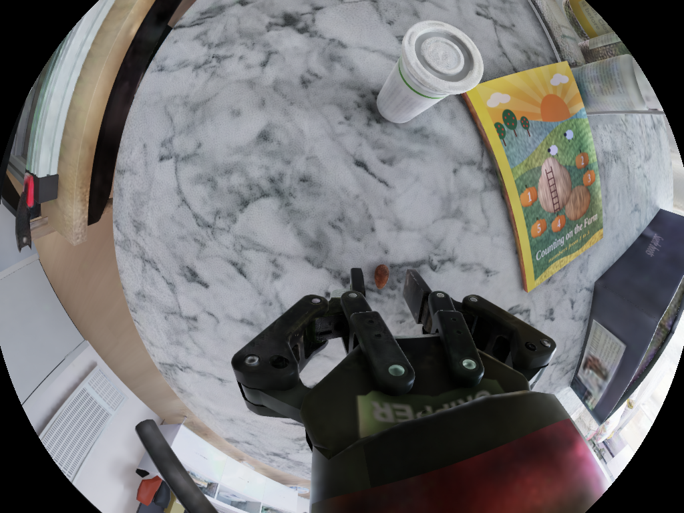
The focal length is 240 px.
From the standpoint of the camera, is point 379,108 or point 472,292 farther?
point 472,292

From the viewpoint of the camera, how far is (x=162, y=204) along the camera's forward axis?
0.163 meters

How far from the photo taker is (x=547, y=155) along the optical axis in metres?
0.142

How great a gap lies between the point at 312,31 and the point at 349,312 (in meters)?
0.191

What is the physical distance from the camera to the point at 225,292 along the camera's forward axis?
191 mm

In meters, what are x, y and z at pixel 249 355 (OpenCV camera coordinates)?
(-0.032, 0.034, 0.074)

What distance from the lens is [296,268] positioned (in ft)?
0.604

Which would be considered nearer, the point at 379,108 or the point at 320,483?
the point at 320,483

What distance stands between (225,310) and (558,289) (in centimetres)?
35.1

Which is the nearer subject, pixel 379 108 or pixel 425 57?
pixel 425 57

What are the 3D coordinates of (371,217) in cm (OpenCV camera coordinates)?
(2.1, -2.8, 17.2)

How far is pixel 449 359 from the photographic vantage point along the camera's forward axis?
0.237ft

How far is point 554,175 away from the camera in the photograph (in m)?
0.147

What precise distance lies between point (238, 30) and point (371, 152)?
14.9 cm

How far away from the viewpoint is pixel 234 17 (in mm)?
112

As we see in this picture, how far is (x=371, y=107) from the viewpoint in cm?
14.5

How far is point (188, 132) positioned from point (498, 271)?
0.286m
